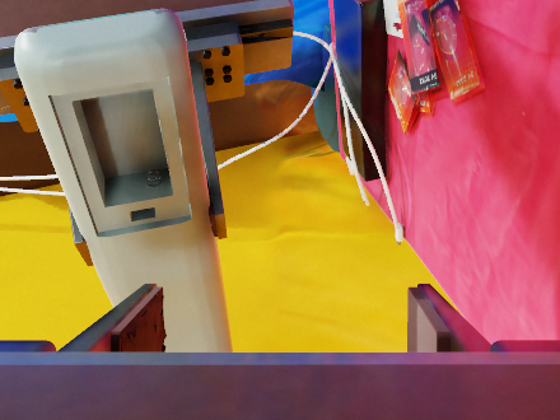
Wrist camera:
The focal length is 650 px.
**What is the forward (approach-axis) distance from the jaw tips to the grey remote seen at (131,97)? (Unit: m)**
0.029 m

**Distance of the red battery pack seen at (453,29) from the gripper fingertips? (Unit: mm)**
260 mm

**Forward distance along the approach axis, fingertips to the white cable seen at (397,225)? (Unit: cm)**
38.0 cm

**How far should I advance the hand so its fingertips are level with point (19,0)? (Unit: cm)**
9.9 cm

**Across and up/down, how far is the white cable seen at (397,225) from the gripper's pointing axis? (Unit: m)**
Right 0.083 m; down 0.029 m

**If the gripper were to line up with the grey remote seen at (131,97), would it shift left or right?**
Left

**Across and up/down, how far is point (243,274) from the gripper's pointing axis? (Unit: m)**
Left 0.055 m; down 0.080 m

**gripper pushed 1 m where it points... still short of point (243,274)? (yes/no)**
No

